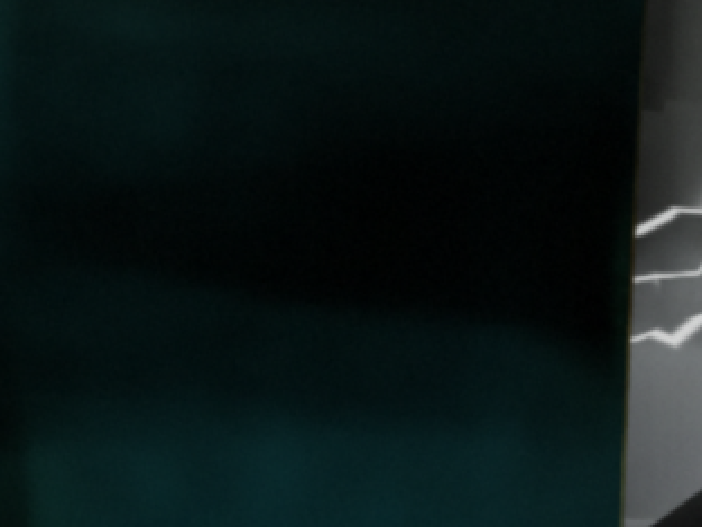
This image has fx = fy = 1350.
How far into the scene is the spot at pixel x=416, y=202, counting from the camera in centimeters? Round it.

15 cm

How far into the scene is the spot at pixel x=63, y=328, counting from the camera in centimeters? Round it.

15 cm

How far into the scene is the spot at pixel x=543, y=218, counting from the camera in centimeters? Round it.

15 cm

How far into the scene is the spot at pixel x=202, y=328, counting from the camera in centimeters? Round it.

15 cm

How far into the scene is the spot at pixel x=330, y=433, counting from the camera in centimeters? Round it.

16 cm

